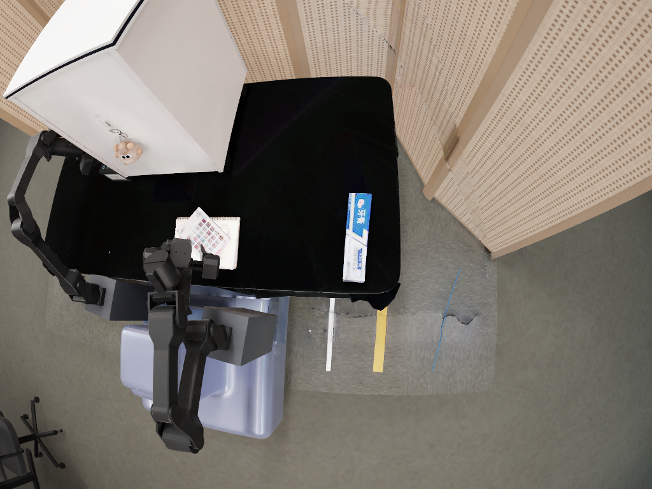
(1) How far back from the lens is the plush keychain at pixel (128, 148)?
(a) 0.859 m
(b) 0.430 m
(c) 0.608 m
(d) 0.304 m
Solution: (c)
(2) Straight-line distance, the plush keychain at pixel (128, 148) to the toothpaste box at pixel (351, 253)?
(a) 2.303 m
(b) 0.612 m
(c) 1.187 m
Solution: (b)
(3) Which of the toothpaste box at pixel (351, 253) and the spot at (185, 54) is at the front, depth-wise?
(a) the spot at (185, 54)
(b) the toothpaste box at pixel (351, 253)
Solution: (a)
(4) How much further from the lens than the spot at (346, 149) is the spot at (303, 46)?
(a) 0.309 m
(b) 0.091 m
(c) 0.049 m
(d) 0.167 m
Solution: (d)
